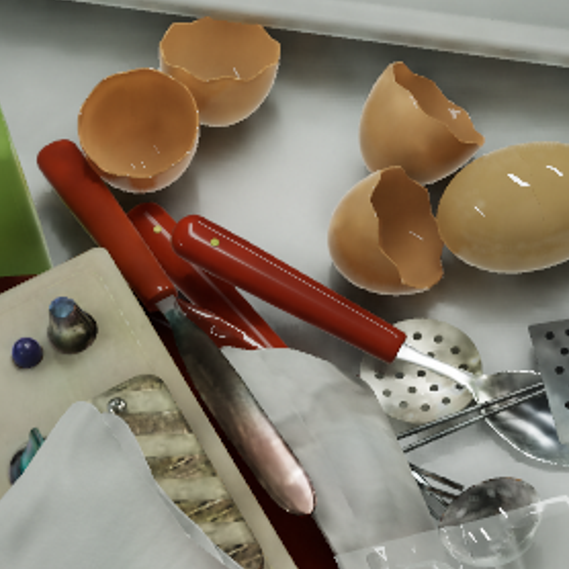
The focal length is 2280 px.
Q: Estimate the distance between the camera and the eggshell at pixel (129, 115). Use metres. Round it.
A: 0.85 m
Q: How far away from the viewer does the egg at pixel (553, 193) sit? Use metres. Round it.
A: 0.78 m
Q: how far away is the red handled utensil at pixel (74, 164) from the camera in this shot
Use metres. Round it.
A: 0.83 m
Q: Compute the norm of the vector from the red handled utensil at pixel (74, 164) to the egg at pixel (553, 193). Use metres. Round it.
A: 0.17 m
